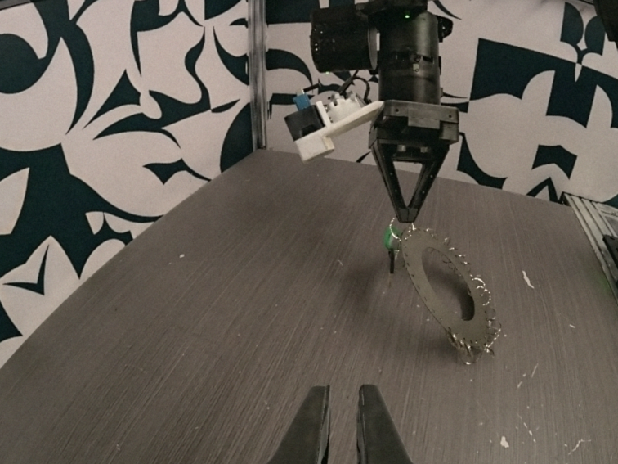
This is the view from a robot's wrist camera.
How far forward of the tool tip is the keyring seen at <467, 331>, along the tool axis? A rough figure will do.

roughly 6 inches

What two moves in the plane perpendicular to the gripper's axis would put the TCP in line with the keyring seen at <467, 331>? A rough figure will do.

right: 4 inches, down: 4 inches

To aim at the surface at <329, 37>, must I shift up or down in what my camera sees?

up

